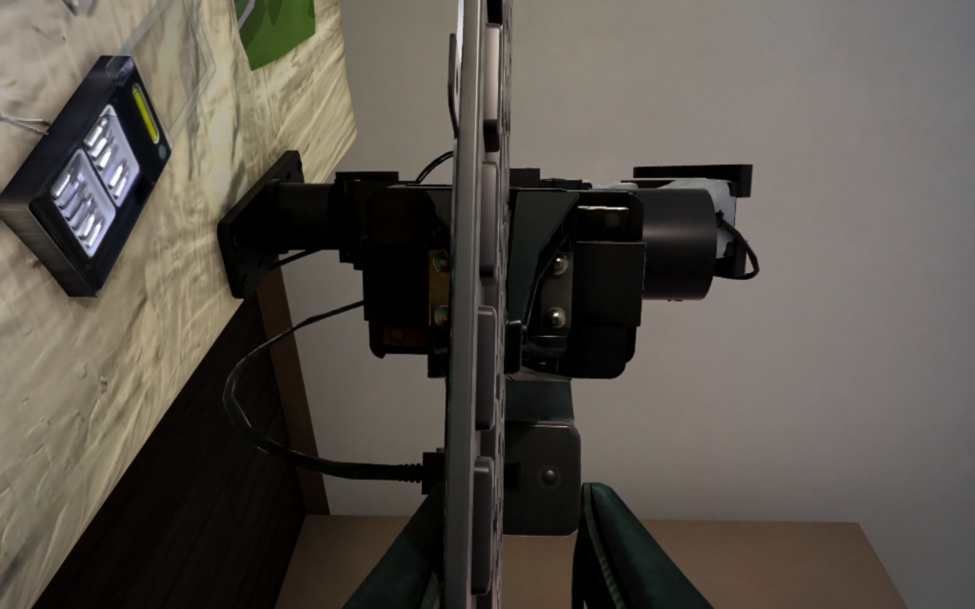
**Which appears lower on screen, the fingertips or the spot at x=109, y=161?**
the fingertips

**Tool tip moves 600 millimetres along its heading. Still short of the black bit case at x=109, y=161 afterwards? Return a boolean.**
false

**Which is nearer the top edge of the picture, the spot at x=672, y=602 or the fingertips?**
the fingertips

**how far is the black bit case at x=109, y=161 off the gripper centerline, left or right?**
left: 209 millimetres

